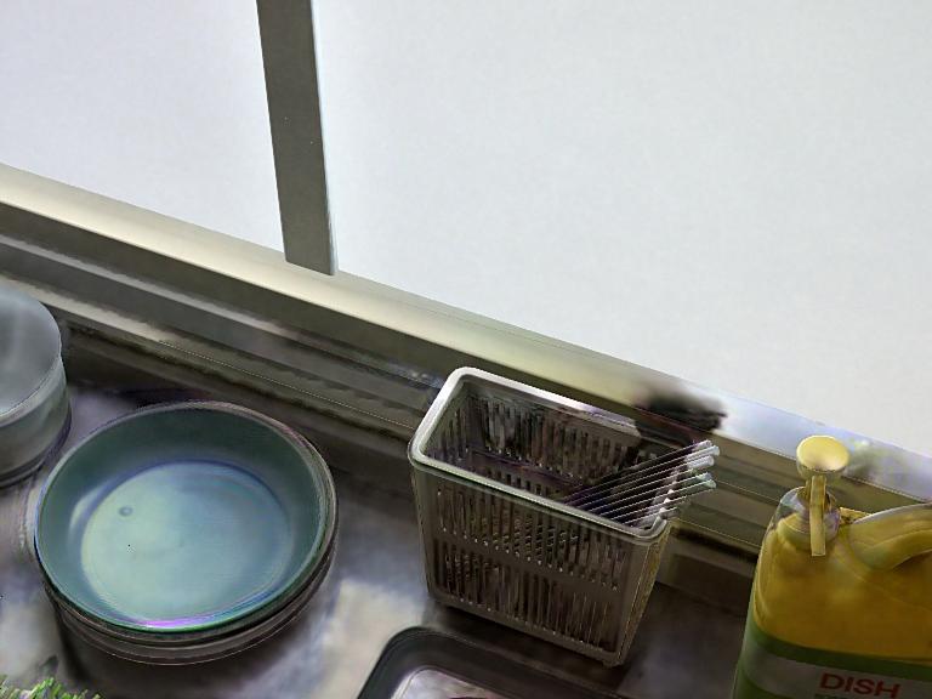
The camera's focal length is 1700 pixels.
What is the width of the teal bowl at pixel (208, 504)?
Side to side, the width of the teal bowl at pixel (208, 504) is about 7.7 inches.
dist the utensil basket at pixel (552, 589) to the teal bowl at pixel (208, 504)?
The Euclidean distance from the utensil basket at pixel (552, 589) to the teal bowl at pixel (208, 504) measures 10.4 inches.
